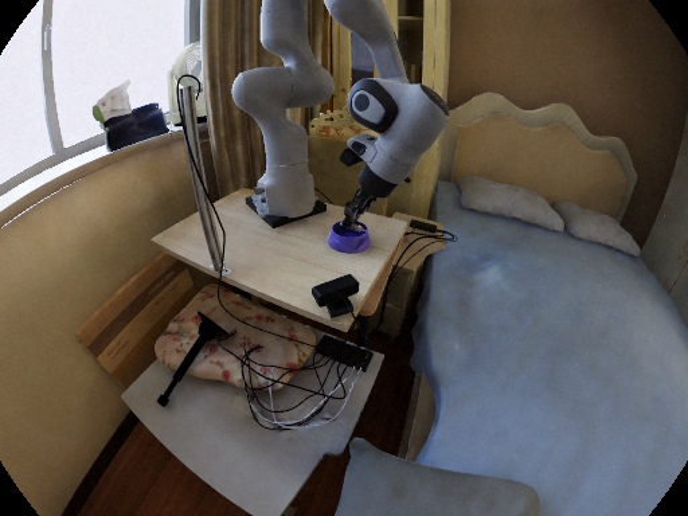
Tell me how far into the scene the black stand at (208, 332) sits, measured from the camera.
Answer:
25.0 inches
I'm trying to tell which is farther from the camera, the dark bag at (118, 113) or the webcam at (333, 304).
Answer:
the dark bag
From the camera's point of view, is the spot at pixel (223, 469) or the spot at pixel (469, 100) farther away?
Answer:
the spot at pixel (469, 100)
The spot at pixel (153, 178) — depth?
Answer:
30.9 inches
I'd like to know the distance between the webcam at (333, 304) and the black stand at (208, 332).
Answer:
15.4 inches
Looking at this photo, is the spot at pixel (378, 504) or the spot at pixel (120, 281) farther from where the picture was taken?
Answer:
the spot at pixel (120, 281)
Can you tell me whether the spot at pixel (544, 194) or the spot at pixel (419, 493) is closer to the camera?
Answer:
the spot at pixel (419, 493)
